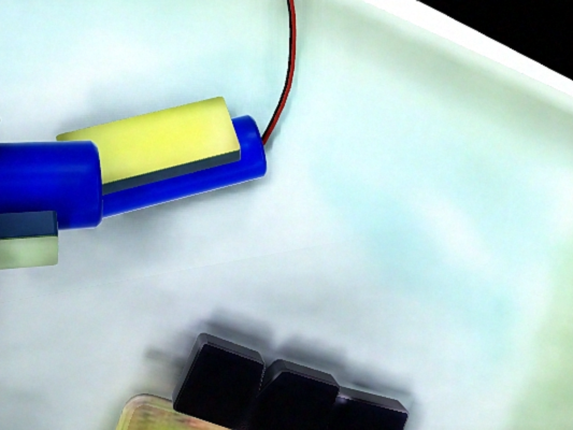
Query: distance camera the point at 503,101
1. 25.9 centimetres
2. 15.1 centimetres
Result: 1. 25.9 centimetres
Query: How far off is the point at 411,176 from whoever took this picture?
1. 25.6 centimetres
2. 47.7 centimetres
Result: 1. 25.6 centimetres
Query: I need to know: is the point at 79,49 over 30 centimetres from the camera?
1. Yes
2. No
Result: 2. No
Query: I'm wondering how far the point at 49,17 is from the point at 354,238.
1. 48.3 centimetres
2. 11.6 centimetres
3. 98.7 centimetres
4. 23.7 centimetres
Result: 2. 11.6 centimetres
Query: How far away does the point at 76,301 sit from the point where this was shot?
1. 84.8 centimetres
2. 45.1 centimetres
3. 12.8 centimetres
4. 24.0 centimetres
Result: 4. 24.0 centimetres
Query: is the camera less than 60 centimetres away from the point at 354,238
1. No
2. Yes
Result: 2. Yes
